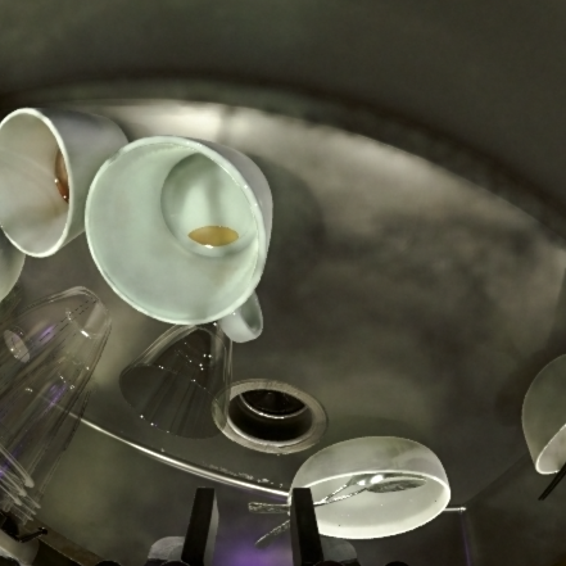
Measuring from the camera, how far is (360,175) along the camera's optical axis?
16.2cm

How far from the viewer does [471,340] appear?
20.5 cm

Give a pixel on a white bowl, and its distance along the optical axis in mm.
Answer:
(379,466), 193 mm

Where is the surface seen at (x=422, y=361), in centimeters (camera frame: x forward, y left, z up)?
(22.0, -11.6, -6.2)

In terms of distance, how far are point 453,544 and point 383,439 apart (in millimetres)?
299

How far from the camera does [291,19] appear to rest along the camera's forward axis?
0.058 m

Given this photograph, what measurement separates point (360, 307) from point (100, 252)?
0.551 ft

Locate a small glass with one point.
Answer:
[185,398]

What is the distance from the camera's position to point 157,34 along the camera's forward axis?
7.2 cm

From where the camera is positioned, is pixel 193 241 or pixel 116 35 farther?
pixel 193 241

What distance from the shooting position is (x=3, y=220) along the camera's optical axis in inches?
5.00

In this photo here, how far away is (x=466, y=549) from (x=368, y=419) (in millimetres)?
326

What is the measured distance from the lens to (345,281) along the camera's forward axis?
197 millimetres

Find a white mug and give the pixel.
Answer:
(203,257)

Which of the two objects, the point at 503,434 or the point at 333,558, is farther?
the point at 503,434

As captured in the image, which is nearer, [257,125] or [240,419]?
[257,125]

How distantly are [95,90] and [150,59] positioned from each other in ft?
0.271

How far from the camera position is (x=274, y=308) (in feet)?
0.705

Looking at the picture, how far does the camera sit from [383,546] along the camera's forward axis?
26.4cm

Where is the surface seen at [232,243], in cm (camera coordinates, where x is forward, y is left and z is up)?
(18.5, 3.1, 2.5)
